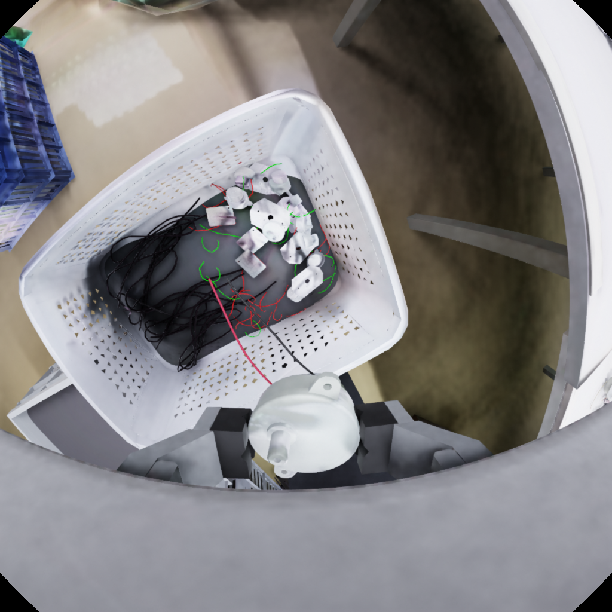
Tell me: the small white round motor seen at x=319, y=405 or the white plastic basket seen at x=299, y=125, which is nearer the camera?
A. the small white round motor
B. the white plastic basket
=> A.
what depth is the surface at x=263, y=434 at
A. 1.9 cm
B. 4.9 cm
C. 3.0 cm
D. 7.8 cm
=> D.
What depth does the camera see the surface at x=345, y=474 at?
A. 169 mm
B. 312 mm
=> B.
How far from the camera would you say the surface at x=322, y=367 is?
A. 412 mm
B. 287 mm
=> A.
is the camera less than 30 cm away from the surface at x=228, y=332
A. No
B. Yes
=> A.
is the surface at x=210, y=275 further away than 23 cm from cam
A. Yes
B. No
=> A.
